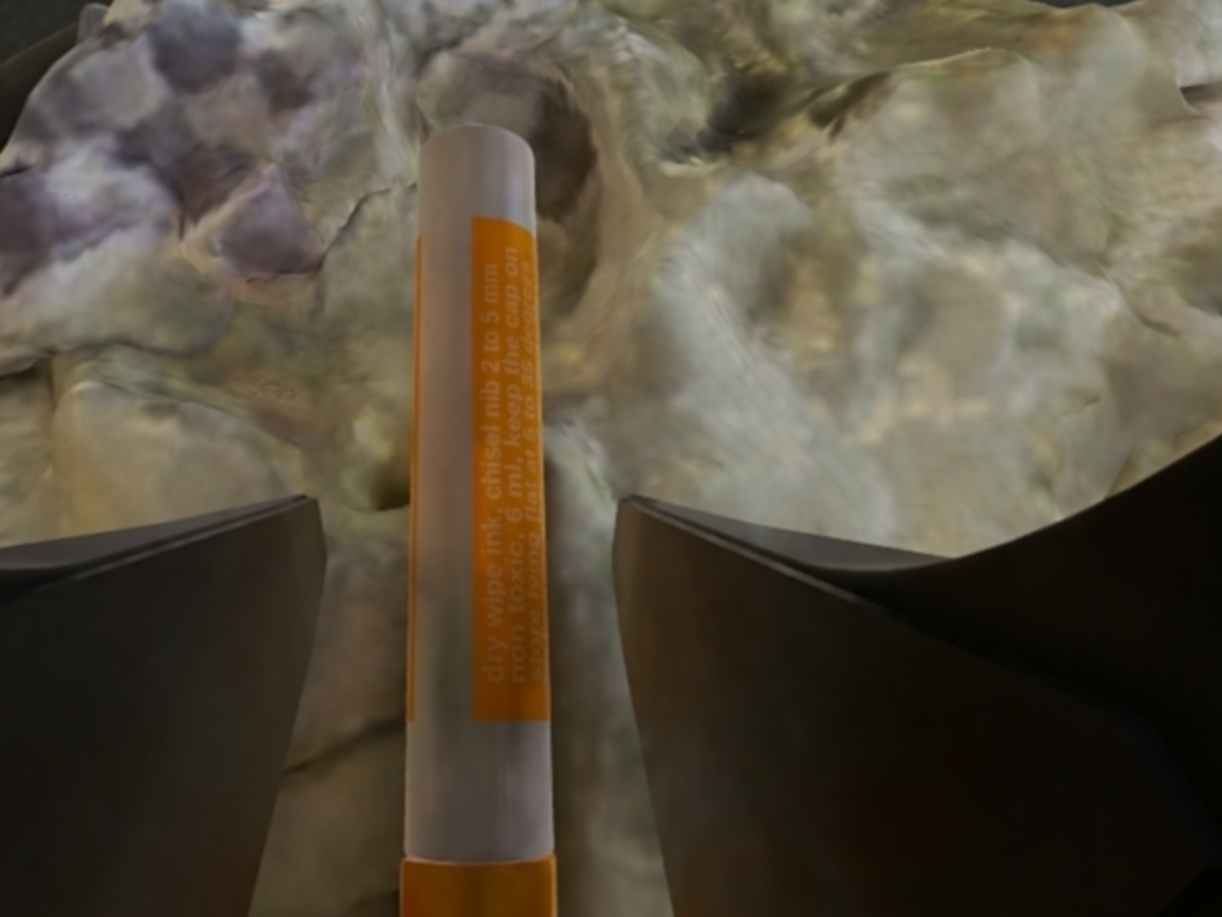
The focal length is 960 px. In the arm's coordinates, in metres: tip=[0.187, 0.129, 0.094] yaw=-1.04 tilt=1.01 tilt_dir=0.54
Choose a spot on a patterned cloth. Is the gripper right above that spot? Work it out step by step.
Patterned cloth: pixel (256, 97)
Going straight down, the gripper lands at: (470, 539)
Offset right in the image ≈ -0.042 m
Offset up in the image ≈ 0.088 m
Image right, in the arm's axes = (cos(yaw), sin(yaw)) = (cos(-1.04), sin(-1.04)) = (0.506, -0.862)
Image up, in the arm's axes = (-sin(yaw), cos(yaw)) = (0.862, 0.506)
Move = offset right × image right + offset up × image up = -0.042 × (0.506, -0.862) + 0.088 × (0.862, 0.506) = (0.055, 0.081) m
New position = tip + move = (0.187, 0.129) + (0.055, 0.081) = (0.242, 0.210) m
Distance to move = √(0.055² + 0.081²) = 0.098 m
Lined up (within 0.02 m)? 0.098 ≥ 0.02, so no
